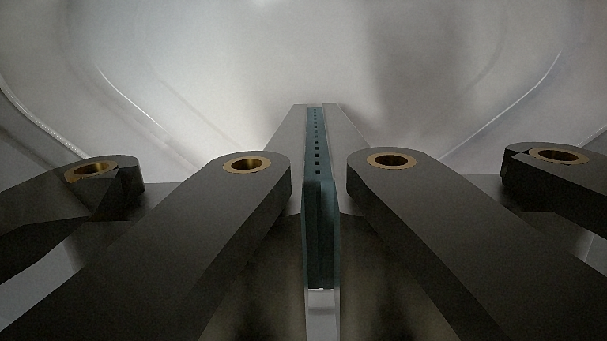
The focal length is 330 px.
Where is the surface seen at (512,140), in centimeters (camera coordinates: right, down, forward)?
(7.1, -1.0, 11.2)

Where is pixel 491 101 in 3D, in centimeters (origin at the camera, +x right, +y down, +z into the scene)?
(6.7, -2.5, 11.7)

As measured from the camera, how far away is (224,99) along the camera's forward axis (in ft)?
0.387

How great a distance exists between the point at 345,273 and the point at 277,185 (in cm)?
1.5

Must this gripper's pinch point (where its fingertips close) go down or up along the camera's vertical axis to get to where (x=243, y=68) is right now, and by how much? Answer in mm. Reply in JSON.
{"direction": "up", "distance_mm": 25}

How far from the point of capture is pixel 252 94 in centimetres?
11.7

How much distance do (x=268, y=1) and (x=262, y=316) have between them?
92 mm

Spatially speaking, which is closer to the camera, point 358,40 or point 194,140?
point 358,40

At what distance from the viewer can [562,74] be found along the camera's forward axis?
4.25 inches

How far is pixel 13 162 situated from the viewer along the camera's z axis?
0.289 feet

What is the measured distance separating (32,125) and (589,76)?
165 millimetres

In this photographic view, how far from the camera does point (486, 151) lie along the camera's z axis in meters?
0.118

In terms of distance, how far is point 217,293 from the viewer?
25mm

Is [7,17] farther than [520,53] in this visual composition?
No

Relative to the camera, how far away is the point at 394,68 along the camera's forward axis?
0.362ft

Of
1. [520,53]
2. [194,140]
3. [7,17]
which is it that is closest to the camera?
[7,17]

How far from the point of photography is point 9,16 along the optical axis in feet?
0.285

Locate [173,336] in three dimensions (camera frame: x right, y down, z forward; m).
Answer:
(-0.008, 0.010, 0.019)

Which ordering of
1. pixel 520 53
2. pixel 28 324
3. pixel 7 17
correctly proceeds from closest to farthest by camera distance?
pixel 28 324 < pixel 7 17 < pixel 520 53

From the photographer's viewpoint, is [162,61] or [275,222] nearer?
[275,222]

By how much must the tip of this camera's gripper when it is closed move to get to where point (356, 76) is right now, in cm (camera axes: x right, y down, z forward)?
(1.4, -2.2, 0.3)

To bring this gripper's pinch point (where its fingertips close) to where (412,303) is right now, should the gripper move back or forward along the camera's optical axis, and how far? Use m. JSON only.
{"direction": "back", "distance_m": 0.067}

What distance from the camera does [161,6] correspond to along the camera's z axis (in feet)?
0.336

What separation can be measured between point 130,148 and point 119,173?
82mm

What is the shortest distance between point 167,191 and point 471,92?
109 millimetres

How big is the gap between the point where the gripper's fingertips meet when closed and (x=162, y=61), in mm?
59
